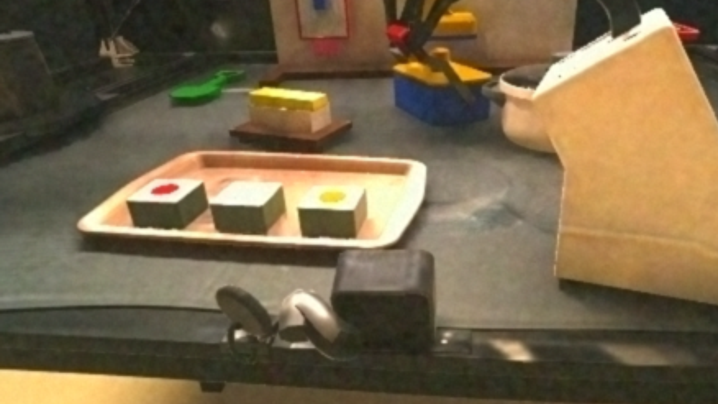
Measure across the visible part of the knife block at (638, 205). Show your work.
Physical size ≈ 13.3 cm
Opposite edges: (570, 57), (682, 298)
Apparent size = √((682 - 570)² + (298 - 57)²) = 266 px
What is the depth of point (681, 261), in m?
0.255
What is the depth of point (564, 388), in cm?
24.1
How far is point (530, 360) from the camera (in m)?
0.236
